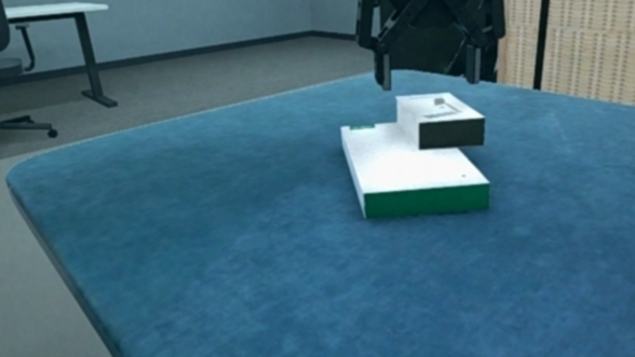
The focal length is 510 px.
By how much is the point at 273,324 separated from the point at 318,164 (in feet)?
0.861

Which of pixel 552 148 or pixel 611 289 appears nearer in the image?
pixel 611 289

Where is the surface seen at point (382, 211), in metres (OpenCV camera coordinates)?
(0.056, 0.028, 0.429)

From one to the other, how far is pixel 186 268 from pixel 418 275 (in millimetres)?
171

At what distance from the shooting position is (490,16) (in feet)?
1.631

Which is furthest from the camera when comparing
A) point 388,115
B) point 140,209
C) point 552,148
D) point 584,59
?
point 584,59

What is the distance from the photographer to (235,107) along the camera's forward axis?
0.808 meters

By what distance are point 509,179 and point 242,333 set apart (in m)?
0.303

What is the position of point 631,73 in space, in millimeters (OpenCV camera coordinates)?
(761, -254, 1163)

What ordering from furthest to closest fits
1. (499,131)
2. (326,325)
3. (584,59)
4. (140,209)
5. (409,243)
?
(584,59)
(499,131)
(140,209)
(409,243)
(326,325)

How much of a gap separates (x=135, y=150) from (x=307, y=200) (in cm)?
27.9

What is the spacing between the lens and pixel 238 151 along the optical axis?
617 mm

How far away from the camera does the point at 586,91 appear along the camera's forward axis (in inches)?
50.36

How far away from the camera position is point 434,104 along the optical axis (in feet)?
1.817

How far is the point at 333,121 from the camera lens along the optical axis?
0.704 metres

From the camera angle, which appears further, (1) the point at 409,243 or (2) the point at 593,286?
(1) the point at 409,243

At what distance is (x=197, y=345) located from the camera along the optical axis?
309 millimetres

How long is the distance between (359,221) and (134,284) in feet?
0.585

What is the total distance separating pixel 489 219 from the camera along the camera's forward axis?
16.38 inches

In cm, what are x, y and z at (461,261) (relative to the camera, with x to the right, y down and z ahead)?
(10.5, 6.0, 36.4)

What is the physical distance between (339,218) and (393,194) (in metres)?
0.052

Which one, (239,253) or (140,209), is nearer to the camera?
(239,253)

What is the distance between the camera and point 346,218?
0.439 meters
